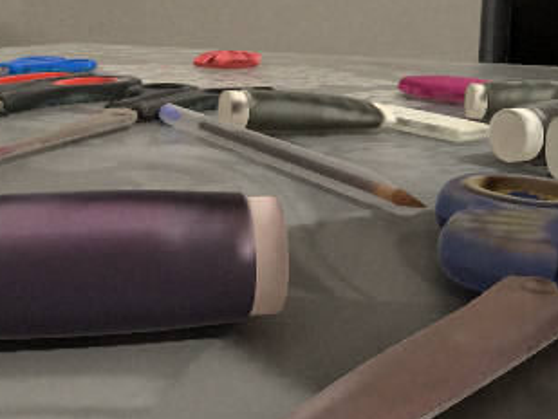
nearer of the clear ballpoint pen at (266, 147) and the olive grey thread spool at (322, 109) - the clear ballpoint pen
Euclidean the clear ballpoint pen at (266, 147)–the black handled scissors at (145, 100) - 10.1 centimeters
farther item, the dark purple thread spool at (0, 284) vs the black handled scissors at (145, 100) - the black handled scissors
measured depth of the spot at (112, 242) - 9.8 centimeters
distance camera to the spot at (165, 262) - 10.0 centimeters
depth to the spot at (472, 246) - 12.5 centimeters
